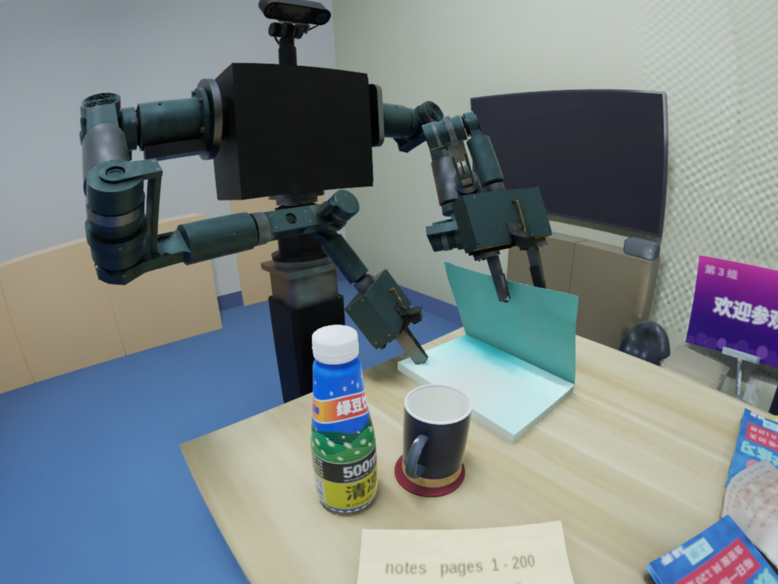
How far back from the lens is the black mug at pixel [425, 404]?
about 44.9 centimetres
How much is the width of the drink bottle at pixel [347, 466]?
about 6.5 centimetres
